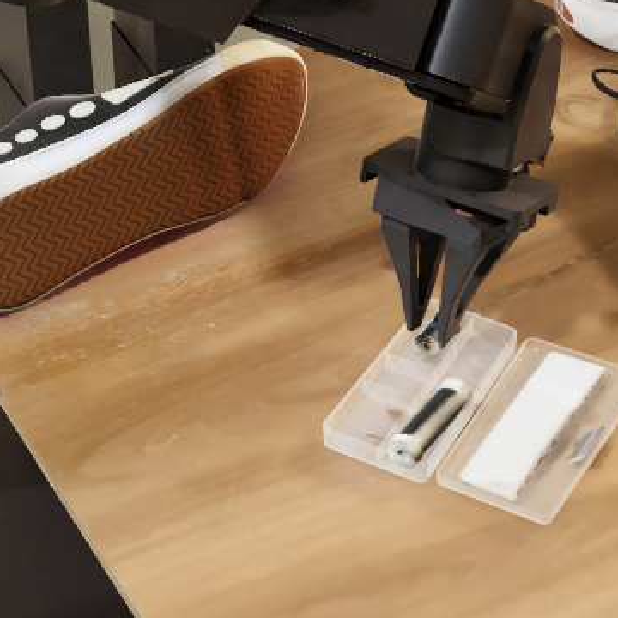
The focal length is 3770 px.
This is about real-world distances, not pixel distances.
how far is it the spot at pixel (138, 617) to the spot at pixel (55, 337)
The distance is about 0.24 m.
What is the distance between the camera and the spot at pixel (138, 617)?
The depth is 2.07 m.
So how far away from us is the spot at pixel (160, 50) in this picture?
Maybe 2.67 m.
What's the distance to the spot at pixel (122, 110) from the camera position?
2.26 m, roughly.
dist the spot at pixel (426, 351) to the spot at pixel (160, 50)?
Somewhere around 0.53 m.
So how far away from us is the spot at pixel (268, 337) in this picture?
The spot at pixel (268, 337) sits about 2.24 m away.
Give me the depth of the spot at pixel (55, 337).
Looks like 2.24 m.
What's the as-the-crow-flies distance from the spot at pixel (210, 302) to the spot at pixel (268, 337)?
Around 0.05 m, point to point.
